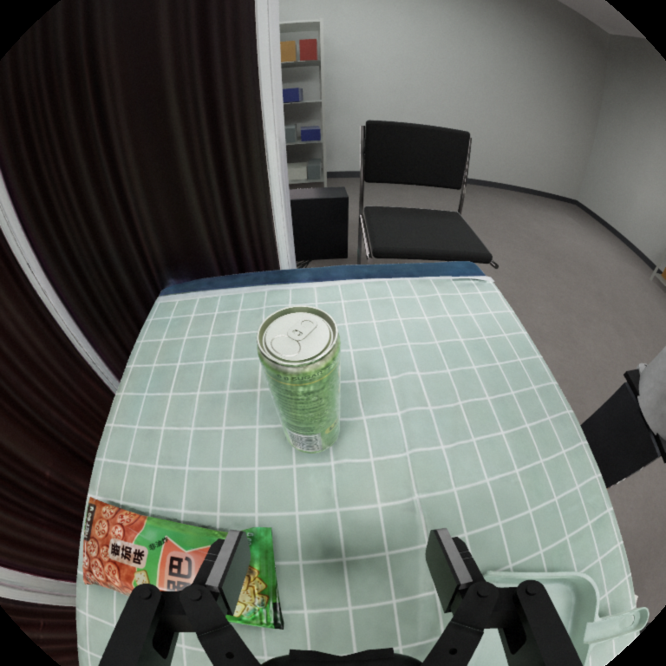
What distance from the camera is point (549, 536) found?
19.2 centimetres

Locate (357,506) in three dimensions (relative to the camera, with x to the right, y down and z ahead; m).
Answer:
(0.023, 0.159, 0.239)

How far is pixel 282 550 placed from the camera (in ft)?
0.690

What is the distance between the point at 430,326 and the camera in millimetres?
400

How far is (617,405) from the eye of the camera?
323 mm

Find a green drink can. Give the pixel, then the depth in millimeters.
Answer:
(290, 341), 188 millimeters

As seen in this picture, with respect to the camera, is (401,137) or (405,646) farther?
(401,137)

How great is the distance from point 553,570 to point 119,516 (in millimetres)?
421

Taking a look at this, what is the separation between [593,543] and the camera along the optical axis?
0.558ft

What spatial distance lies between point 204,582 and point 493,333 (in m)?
0.431

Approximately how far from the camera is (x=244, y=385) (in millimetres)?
336

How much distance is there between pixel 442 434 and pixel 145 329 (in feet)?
1.444

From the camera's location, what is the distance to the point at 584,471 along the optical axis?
0.759 ft

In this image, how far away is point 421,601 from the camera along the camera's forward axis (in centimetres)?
17.1

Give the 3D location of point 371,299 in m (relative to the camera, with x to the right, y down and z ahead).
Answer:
(0.058, -0.050, 0.439)

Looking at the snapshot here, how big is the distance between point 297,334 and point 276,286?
0.289m

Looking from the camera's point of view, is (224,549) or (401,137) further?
(401,137)

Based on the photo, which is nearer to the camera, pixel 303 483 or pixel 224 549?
pixel 224 549
